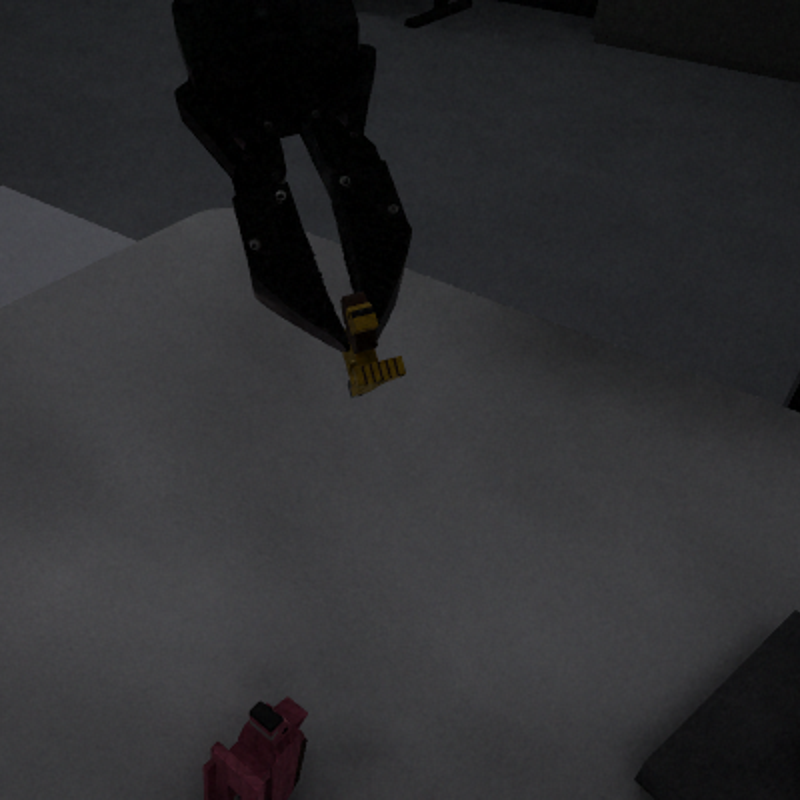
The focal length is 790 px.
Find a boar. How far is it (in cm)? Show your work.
Pixel: (275, 737)
Edge pixels: (212, 747), (305, 747)
Size in the image = 305 − 212 = 93 px
Physical size ≈ 3.6 cm
Depth = focal length × physical size / size in the image = 790 × 3.6 / 93 = 30.6 cm
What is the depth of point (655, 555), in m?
0.424
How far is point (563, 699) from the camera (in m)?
0.355
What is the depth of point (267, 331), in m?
0.578
